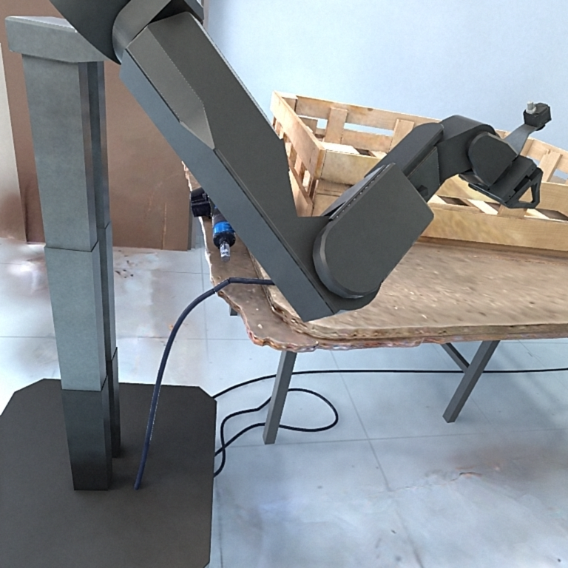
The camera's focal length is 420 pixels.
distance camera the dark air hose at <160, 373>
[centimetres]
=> 95.4 cm.
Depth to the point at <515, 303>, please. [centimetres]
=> 102.7 cm.
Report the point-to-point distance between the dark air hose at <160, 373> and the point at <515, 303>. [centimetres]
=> 86.0 cm.
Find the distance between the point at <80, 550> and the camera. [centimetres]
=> 94.0 cm.
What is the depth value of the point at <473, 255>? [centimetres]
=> 124.4 cm.
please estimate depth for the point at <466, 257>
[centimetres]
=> 122.4 cm.
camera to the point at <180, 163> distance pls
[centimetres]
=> 245.6 cm.
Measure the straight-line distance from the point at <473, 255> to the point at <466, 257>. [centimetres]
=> 3.7 cm.
